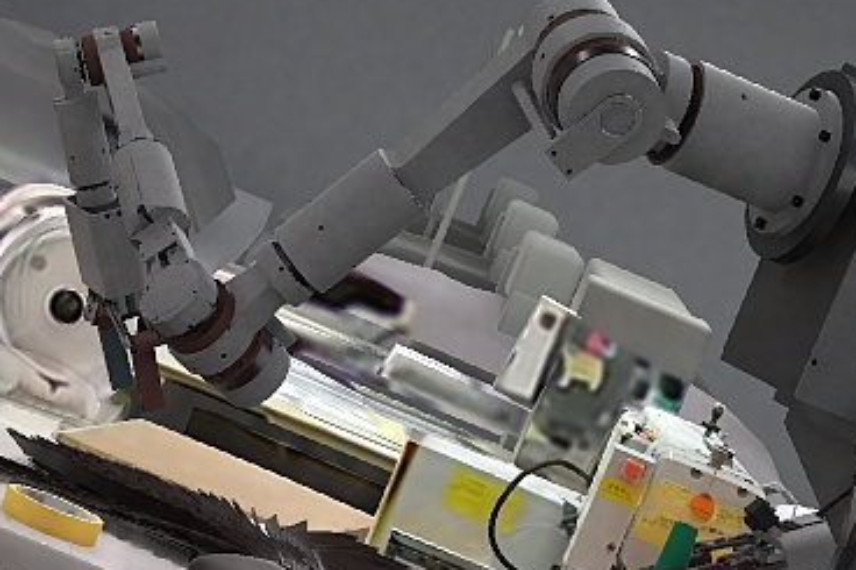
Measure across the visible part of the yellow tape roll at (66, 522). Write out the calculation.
True size ≈ 9.1 cm
Opposite edges: (5, 497), (99, 534)
Size in pixels = √((99 - 5)² + (534 - 497)²) = 101 px
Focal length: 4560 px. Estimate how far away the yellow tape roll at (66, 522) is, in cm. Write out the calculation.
Depth = focal length × true size / size in pixels = 4560 × 9.1 / 101 = 410.9 cm
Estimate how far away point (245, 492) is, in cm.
500.0
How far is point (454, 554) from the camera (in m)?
4.666
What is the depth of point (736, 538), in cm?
422.1
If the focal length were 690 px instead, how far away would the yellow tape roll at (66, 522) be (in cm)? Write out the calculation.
Depth = focal length × true size / size in pixels = 690 × 9.1 / 101 = 62.2 cm
